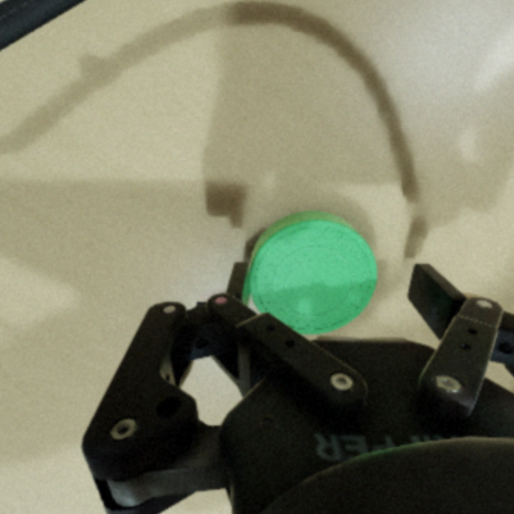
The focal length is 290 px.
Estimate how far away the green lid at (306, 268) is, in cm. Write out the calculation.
Real size: about 7.0 cm
Opposite edges: (257, 242), (368, 301)
Size in pixels = sqrt((368 - 257)^2 + (301 - 242)^2) = 126 px
Distance = focal length * real size / size in pixels = 290 * 7.0 / 126 = 16.1 cm
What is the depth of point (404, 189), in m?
0.158
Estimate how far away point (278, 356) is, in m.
0.080
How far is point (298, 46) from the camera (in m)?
0.132
